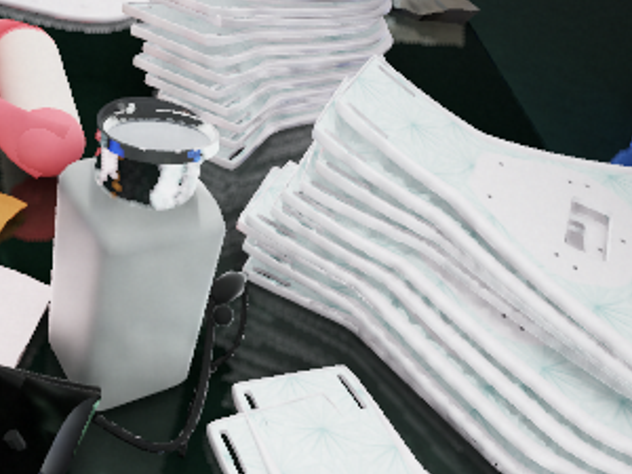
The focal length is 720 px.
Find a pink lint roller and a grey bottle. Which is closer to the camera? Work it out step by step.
Pink lint roller: pixel (34, 68), depth ≈ 45.2 cm
Grey bottle: pixel (131, 272), depth ≈ 27.1 cm
Compare the depths: 27.1 < 45.2
Answer: grey bottle
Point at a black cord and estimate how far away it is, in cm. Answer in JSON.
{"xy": [224, 283], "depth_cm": 34.4}
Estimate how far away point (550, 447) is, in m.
0.318
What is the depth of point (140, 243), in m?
0.265
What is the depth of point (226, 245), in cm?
43.7
